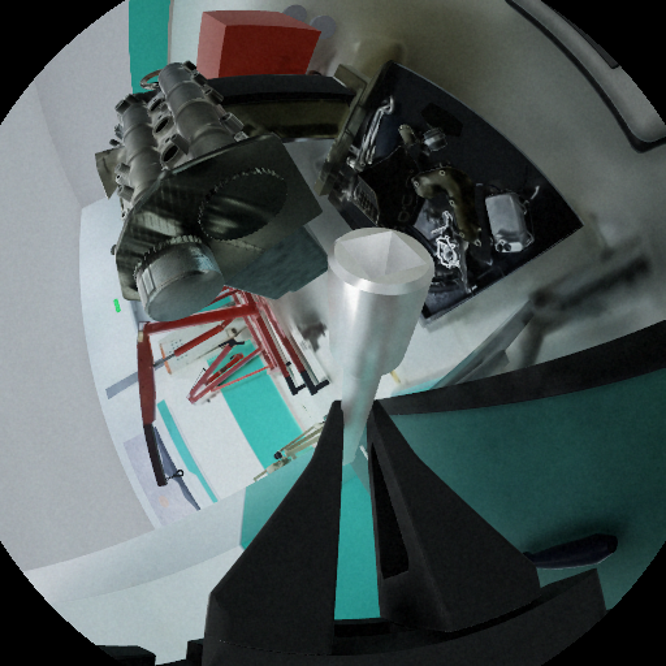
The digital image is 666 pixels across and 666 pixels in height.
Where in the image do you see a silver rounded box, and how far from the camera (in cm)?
(505, 228), 52.3 cm

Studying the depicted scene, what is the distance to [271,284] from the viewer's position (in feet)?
1.654

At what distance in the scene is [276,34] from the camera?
20.86 inches

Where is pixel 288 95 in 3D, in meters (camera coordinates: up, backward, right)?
(0.692, -0.567, -0.131)

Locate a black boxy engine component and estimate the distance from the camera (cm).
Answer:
(384, 206), 81.3 cm

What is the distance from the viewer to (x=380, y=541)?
6.8cm

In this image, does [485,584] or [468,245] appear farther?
[468,245]

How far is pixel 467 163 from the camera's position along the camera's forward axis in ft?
1.847

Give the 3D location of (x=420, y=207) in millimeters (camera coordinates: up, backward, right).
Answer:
(402, -771, 281)

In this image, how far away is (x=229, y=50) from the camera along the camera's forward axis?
0.522m

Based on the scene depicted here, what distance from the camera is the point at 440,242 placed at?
0.741 meters

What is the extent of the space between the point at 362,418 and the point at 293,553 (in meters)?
0.053

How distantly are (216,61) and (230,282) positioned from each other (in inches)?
38.90

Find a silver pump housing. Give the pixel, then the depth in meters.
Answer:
[450, 253], 0.733 meters

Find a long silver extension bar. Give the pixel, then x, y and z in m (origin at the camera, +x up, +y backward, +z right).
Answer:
(371,269), at (0.012, -0.049, 0.007)

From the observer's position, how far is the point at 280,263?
44.4 centimetres

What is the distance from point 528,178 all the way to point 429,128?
1.021ft

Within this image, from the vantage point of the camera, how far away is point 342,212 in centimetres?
107.5

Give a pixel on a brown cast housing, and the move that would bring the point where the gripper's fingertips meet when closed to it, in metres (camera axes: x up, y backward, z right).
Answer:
(453, 178), offset (0.433, -0.484, 0.308)

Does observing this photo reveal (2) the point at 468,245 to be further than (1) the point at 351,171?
No

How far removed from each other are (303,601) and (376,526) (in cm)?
5.6

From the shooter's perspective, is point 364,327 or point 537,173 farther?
point 537,173
